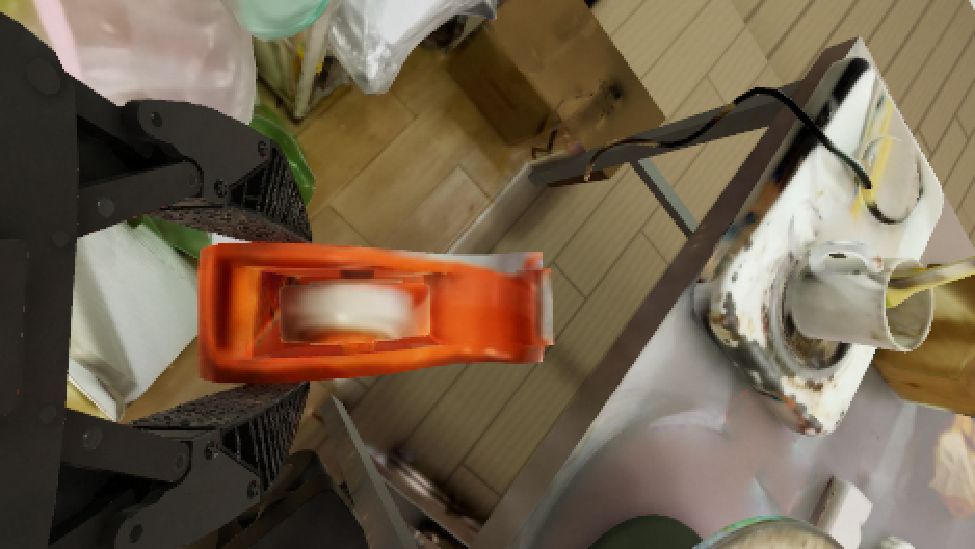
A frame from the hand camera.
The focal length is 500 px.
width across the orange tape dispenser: 4.6 centimeters
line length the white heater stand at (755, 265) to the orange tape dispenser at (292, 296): 43.4 centimeters
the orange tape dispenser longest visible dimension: 13.0 centimeters
